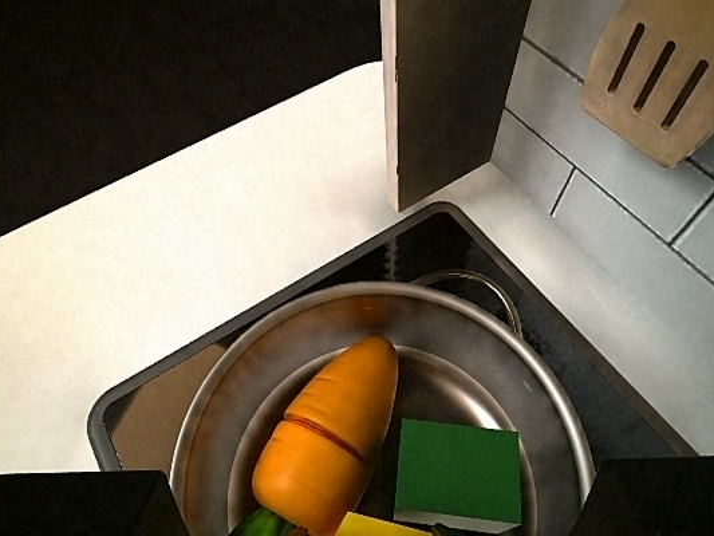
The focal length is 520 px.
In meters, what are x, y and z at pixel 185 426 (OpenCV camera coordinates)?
(-0.052, 0.048, 0.159)

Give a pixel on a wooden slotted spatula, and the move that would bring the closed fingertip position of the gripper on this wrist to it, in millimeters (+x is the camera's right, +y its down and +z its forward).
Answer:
(618,95), offset (78, -132, 9)

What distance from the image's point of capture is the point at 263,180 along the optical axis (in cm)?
28.1

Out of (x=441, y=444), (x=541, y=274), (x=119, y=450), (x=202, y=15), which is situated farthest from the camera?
(x=202, y=15)

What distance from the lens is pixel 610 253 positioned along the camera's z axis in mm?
236

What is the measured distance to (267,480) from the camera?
166mm

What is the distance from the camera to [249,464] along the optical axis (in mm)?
200

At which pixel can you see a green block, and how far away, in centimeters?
(442, 471), 16.0 centimeters

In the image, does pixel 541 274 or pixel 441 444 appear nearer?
pixel 441 444

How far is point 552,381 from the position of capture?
16.1 cm

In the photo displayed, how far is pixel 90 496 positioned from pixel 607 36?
0.17m

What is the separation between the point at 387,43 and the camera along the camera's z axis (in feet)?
0.60

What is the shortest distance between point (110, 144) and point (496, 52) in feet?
3.44

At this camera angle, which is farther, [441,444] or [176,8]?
[176,8]

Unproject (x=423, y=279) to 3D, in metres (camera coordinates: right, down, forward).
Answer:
(0.025, 0.004, 0.192)

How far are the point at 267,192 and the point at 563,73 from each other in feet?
0.50

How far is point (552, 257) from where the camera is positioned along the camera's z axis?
0.25 meters

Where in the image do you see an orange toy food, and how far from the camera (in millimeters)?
(348, 391), 179 millimeters

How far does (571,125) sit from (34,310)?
257 mm

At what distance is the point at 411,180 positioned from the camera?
0.25 meters
